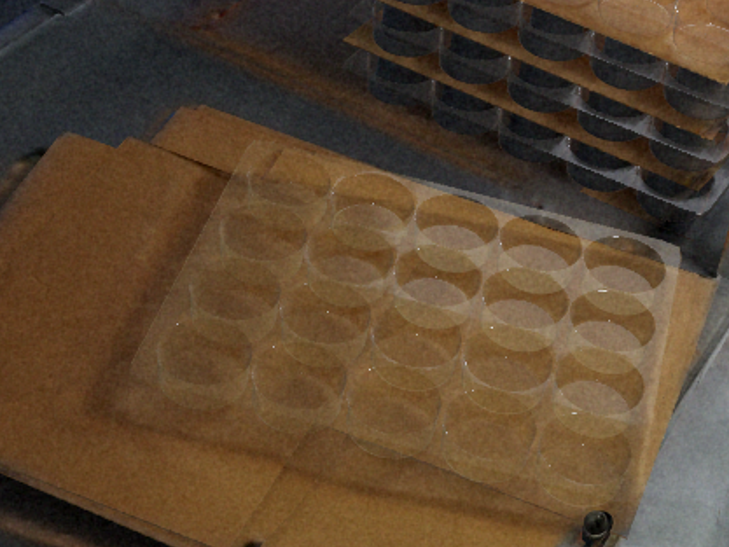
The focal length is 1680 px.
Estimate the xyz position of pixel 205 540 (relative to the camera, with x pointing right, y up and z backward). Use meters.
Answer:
(-0.157, -0.268, -1.722)

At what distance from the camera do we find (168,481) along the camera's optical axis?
69.88 inches

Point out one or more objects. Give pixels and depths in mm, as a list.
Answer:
- clear tray (327, 311): 1977 mm

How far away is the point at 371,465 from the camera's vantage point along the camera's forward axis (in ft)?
6.004

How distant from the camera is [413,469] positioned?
1830mm

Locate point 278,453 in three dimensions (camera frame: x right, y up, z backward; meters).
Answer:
(-0.090, -0.191, -1.817)

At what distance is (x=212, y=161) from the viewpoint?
7.243ft

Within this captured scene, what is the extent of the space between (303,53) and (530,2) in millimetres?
434

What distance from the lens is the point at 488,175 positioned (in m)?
2.248

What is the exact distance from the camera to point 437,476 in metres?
1.825

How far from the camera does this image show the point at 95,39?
7.916 feet

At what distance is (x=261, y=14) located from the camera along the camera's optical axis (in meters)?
2.494
